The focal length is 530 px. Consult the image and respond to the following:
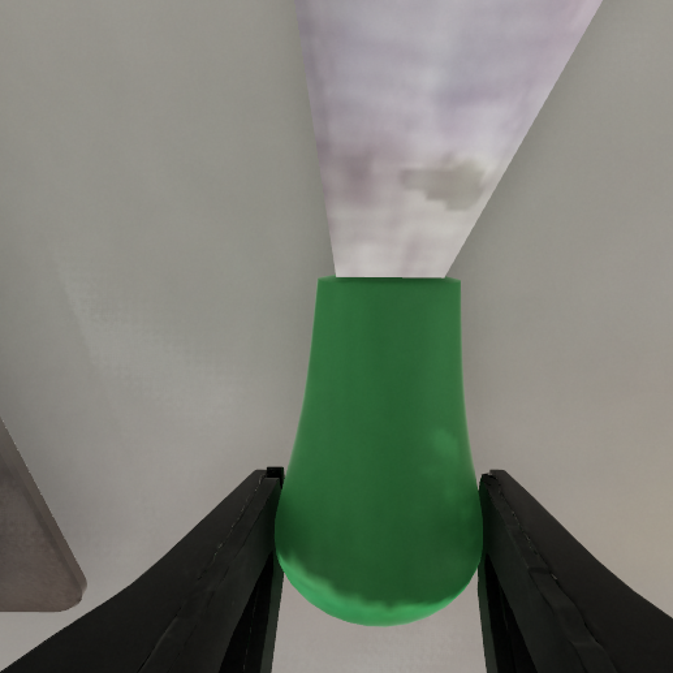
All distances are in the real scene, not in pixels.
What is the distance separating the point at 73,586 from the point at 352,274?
0.347 ft

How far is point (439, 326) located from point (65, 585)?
0.363ft

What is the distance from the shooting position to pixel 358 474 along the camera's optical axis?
7.6cm

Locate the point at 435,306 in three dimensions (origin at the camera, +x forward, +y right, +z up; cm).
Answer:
(7.5, 1.4, 0.4)

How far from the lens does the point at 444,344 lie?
7.7cm

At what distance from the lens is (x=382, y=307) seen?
0.074 meters

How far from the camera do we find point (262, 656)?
8.0 centimetres

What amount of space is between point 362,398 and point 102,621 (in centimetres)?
4.0

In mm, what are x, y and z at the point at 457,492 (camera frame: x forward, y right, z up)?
(79, 18, -23)

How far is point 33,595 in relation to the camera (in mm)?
130

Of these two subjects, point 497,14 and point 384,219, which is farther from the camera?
point 384,219

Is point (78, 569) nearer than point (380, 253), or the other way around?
point (380, 253)

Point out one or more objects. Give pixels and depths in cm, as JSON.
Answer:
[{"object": "green handled scraper", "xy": [383, 14], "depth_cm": 4.7}]

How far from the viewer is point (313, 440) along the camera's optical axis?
79mm

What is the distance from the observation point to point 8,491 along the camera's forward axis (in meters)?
0.111

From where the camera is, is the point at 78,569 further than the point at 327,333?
Yes

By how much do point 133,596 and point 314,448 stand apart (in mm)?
30

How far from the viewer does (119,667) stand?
4.8 cm
